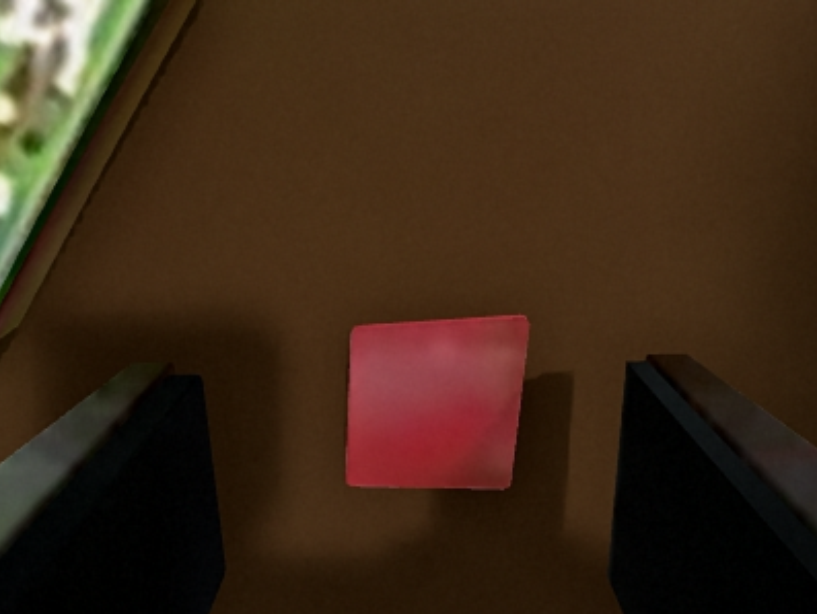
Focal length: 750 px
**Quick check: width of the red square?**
around 1 in

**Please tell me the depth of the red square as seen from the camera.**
around 4 in

